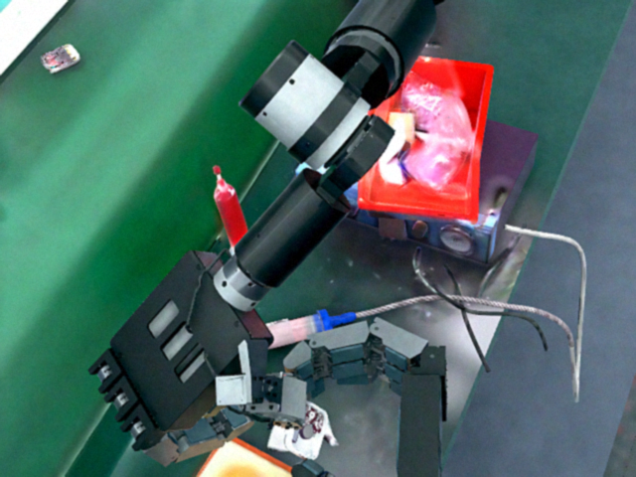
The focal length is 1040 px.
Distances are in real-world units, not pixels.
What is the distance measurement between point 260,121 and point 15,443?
569mm

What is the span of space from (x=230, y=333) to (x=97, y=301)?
47.7 centimetres

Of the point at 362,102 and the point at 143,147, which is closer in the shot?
the point at 362,102

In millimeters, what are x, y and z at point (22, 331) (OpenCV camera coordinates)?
(-356, 112, 1248)

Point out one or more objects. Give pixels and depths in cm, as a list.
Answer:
- pink plastic bags (426, 102): 129.1 cm
- small rounded block (52, 63): 153.6 cm
- red capped dispenser (225, 197): 120.7 cm
- braided cord (471, 300): 123.0 cm

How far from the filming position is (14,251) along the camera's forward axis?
4.346 ft

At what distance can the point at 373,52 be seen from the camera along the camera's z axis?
835 millimetres

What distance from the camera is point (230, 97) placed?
58.24 inches

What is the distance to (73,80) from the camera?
151.8 centimetres

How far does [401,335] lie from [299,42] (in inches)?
28.24

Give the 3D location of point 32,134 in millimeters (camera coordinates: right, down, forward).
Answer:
(-401, -146, 1454)

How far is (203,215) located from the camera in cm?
134.7

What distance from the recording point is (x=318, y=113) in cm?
76.5

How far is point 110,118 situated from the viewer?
1465mm

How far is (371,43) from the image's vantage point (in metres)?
0.844

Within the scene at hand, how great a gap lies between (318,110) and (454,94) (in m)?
0.572

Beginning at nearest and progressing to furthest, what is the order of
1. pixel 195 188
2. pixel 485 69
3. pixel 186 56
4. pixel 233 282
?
pixel 233 282, pixel 485 69, pixel 195 188, pixel 186 56

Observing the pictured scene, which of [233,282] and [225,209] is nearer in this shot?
[233,282]
